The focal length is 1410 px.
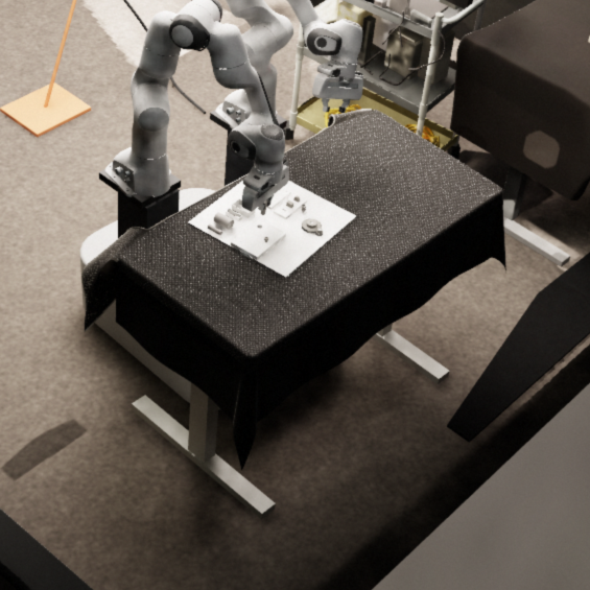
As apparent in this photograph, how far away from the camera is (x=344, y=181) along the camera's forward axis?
4.656 meters

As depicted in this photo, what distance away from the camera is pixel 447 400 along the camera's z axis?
5.060m

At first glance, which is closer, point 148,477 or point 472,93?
point 148,477

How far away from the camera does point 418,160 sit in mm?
4772

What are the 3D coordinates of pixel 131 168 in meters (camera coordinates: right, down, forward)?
(-0.516, -0.398, 4.444)

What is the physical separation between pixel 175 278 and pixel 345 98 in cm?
84.7

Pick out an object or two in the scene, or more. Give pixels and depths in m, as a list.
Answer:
- black angular panel (526, 356): 5.238 m
- desk (565, 105): 5.233 m

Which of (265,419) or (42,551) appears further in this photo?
(265,419)

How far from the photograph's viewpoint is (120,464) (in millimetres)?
4729

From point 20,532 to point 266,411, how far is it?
0.907m

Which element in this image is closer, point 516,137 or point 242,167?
point 242,167

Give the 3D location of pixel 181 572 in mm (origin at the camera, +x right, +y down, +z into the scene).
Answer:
(-355, 867, 4433)

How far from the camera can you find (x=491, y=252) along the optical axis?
483.5 centimetres

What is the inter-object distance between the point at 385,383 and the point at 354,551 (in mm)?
759

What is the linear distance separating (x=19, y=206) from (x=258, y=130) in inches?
69.59

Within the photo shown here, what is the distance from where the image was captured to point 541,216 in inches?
230.99

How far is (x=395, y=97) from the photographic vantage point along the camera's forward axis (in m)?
5.582

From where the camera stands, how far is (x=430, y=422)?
4977 mm
